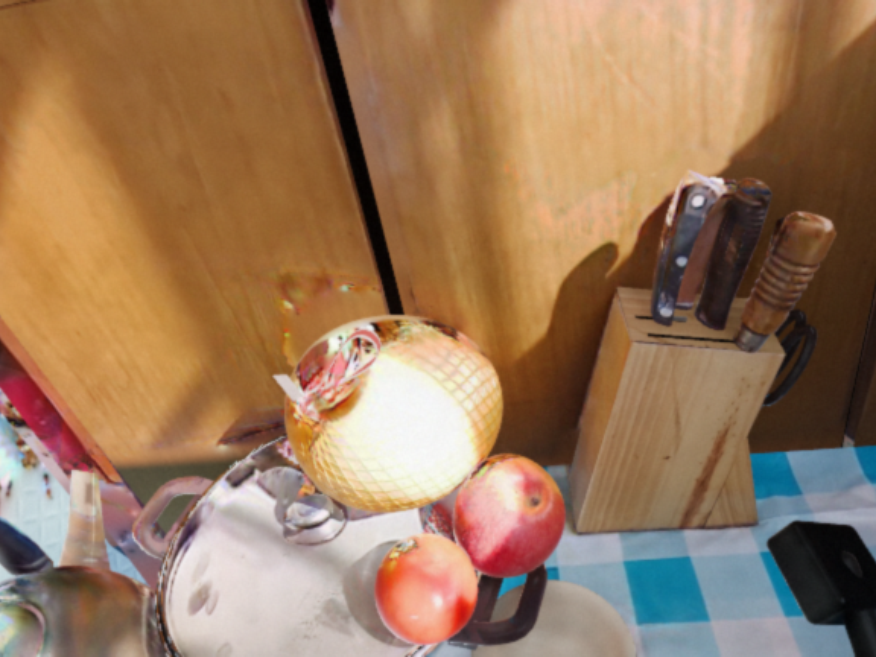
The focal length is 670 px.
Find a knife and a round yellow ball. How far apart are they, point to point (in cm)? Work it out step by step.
Knife: pixel (783, 259), depth ≈ 41.1 cm
Round yellow ball: pixel (420, 429), depth ≈ 44.1 cm
Difference across the image ≈ 25.0 cm
Depth difference = 44.1 − 41.1 = 3.0 cm
Distance = √(difference across the image² + depth difference²) = √(25.0² + 3.0²) = 25.2 cm
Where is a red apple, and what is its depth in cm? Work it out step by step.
Pixel: (504, 533)
Edge pixels: (509, 453), (509, 577)
Span in pixels = 577 − 453 = 124 px
Physical span ≈ 8.5 cm
Distance from the camera = focal length × physical span ÷ span in pixels = 670 × 8.5 ÷ 124 = 45.9 cm
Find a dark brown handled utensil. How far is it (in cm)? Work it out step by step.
Pixel: (730, 268)
Edge pixels: (707, 326), (757, 179)
Span in pixels = √((757 − 707)² + (326 − 179)²) = 155 px
Physical span ≈ 10.7 cm
Distance from the camera = focal length × physical span ÷ span in pixels = 670 × 10.7 ÷ 155 = 46.3 cm
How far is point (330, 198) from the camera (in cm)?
50.1
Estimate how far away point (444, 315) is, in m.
0.539
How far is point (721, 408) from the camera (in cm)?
49.4
